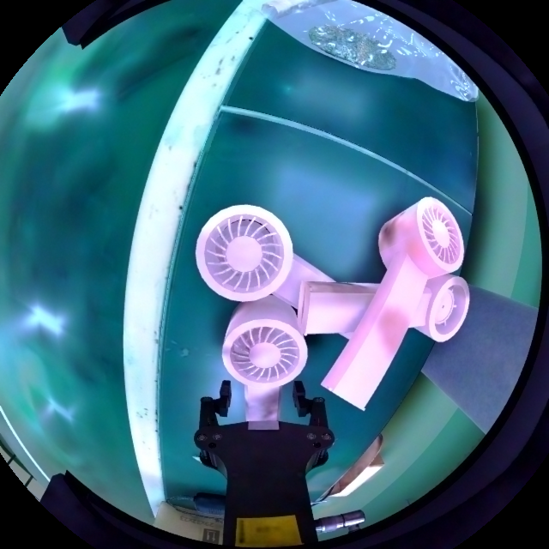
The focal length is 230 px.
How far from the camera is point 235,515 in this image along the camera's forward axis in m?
0.061

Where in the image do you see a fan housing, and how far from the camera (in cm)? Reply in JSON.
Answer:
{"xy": [416, 250], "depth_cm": 13.5}

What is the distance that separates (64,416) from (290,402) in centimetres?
40.7

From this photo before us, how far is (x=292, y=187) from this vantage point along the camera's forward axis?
17.6 cm

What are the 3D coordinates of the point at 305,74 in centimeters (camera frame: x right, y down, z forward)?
(3.0, -19.0, 15.3)

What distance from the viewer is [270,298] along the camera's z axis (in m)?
0.180

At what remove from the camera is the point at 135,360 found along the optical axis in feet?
0.648

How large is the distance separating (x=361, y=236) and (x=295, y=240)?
6.0 cm

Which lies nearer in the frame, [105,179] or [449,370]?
[105,179]

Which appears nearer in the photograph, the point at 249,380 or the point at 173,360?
the point at 249,380

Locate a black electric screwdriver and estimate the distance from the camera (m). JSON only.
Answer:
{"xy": [208, 503], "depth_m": 0.231}

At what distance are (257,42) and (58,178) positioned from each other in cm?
26.1

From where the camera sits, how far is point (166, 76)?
0.478ft

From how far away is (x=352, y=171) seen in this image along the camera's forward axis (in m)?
0.175

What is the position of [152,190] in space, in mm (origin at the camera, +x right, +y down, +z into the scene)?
(-107, -74, 168)

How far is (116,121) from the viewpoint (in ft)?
0.495

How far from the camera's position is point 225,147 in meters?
0.165

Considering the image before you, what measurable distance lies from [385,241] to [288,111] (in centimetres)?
13.9

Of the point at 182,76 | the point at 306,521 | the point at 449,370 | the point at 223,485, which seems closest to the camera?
the point at 306,521
